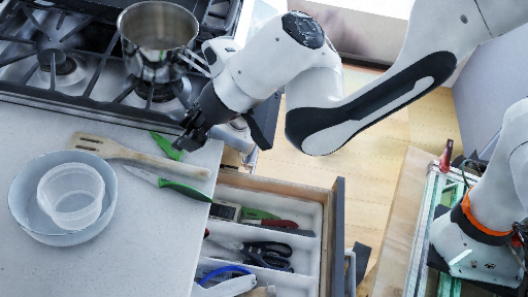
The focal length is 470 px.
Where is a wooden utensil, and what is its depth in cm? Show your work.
Location: (112, 151)
Opposite edges: (70, 139), (210, 175)
Apparent size = sqrt((210 - 70)^2 + (175 - 139)^2) = 145 px
True size ≈ 29.7 cm
Depth = focal length * true size / apparent size = 470 * 29.7 / 145 = 96.3 cm
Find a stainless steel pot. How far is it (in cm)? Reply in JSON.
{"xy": [155, 44], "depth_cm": 111.6}
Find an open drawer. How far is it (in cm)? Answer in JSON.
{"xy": [333, 276], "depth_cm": 92.2}
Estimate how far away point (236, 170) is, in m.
1.113
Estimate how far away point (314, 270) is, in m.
1.001
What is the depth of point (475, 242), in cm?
99.4
